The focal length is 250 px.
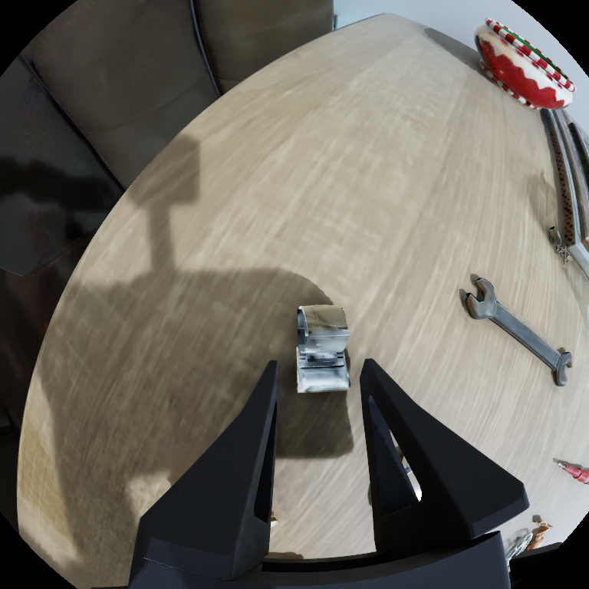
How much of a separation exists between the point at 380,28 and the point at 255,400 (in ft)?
1.49

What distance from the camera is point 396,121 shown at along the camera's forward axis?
14.7cm

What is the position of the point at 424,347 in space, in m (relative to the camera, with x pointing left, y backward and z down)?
(-0.066, -0.114, 0.027)

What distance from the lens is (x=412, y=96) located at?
0.514 feet

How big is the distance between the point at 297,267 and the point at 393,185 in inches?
3.11

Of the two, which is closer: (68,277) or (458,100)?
(458,100)

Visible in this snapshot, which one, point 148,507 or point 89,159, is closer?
point 148,507

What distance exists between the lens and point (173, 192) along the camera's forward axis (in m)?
0.13

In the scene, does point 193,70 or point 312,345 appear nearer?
point 312,345

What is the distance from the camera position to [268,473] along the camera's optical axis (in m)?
0.07

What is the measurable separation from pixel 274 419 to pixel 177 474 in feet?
0.25

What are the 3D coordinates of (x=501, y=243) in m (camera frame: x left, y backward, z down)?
(-0.140, -0.127, -0.034)

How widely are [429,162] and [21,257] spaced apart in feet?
3.22

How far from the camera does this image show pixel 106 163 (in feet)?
1.39

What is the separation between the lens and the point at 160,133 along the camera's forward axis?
44.7 cm

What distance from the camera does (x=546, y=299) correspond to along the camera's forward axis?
0.391 feet

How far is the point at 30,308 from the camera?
551 millimetres
